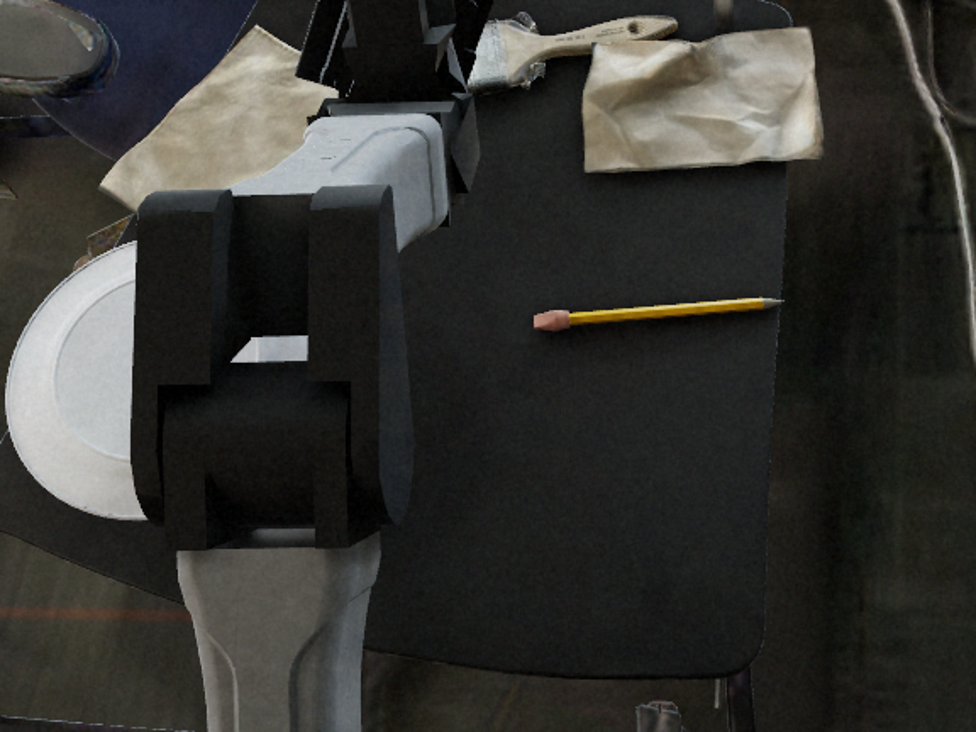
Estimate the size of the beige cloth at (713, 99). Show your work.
Physical size ≈ 16.5 cm
Edges: (581, 110), (818, 91)
Size in the image = √((818 - 581)² + (110 - 91)²) = 238 px
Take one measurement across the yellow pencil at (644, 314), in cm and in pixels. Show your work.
Physical size ≈ 15.5 cm
Edges: (533, 321), (768, 307)
Size in the image = √((768 - 533)² + (321 - 307)²) = 235 px
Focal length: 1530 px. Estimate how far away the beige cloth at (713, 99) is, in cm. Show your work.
Distance from the camera = focal length × physical size / size in the image = 1530 × 16.5 / 238 = 106.1 cm
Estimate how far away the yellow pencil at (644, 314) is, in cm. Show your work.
Distance from the camera = focal length × physical size / size in the image = 1530 × 15.5 / 235 = 100.9 cm
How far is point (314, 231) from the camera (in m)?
0.55
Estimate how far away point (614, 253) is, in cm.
103.0
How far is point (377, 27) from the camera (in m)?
0.78
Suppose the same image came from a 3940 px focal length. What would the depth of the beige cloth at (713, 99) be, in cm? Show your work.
Distance from the camera = focal length × physical size / size in the image = 3940 × 16.5 / 238 = 273.2 cm
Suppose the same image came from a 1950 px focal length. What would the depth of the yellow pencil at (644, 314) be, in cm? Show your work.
Distance from the camera = focal length × physical size / size in the image = 1950 × 15.5 / 235 = 128.6 cm
